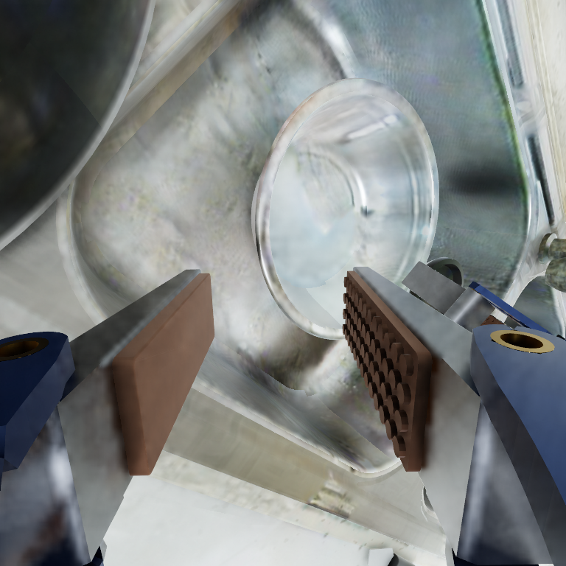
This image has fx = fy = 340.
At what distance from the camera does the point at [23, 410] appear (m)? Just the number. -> 0.028
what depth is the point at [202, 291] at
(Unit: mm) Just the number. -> 88
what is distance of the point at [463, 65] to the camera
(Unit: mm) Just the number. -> 309
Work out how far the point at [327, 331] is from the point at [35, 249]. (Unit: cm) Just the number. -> 25.0
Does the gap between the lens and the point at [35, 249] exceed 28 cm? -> no
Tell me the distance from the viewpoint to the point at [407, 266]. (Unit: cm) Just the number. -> 40.3
